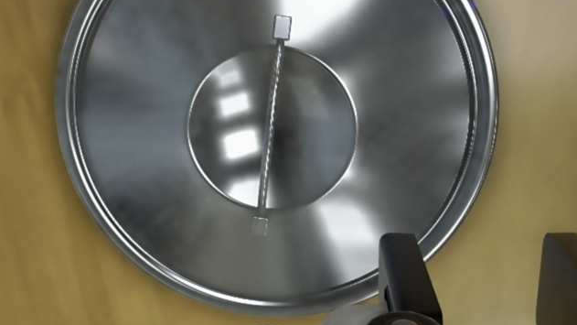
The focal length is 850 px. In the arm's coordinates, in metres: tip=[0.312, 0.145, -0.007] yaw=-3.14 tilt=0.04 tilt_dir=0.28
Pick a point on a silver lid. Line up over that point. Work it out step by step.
Silver lid: pixel (303, 6)
Going straight down, the gripper lands at: (436, 171)
Error right in the image ≈ -0.036 m
Error up in the image ≈ 0.045 m
Image right, in the arm's axes = (cos(yaw), sin(yaw)) = (cos(-3.14), sin(-3.14)) = (-1.000, -0.002)
Image up, in the arm's axes = (-sin(yaw), cos(yaw)) = (0.002, -1.000)
Move = error right * image right + error up * image up = -0.036 * (-1.000, -0.002) + 0.045 * (0.002, -1.000) = (0.036, -0.045) m
Goal = tip + move = (0.312, 0.145) + (0.036, -0.045) = (0.348, 0.100) m
Length of the move = sqrt(0.036^2 + (-0.045)^2) = 0.058 m
Already lined up (within 0.02 m)? 0.058 >= 0.02, so no
